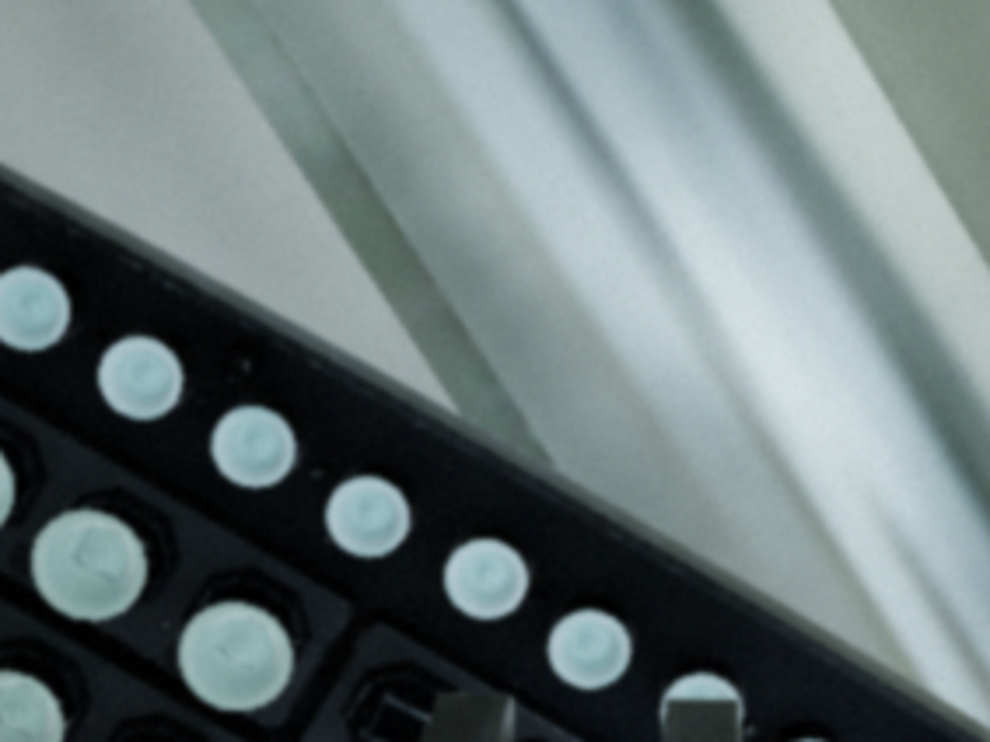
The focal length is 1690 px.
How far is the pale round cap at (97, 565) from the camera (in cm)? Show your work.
Physical size: about 1.4 cm
Edge pixels: (31, 565), (146, 565)
Apparent size = 146 - 31 = 115 px
Distance = focal length * physical size / apparent size = 1690 * 1.4 / 115 = 20.6 cm
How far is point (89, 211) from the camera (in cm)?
20.4
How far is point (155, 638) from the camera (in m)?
0.210
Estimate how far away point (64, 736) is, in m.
0.210
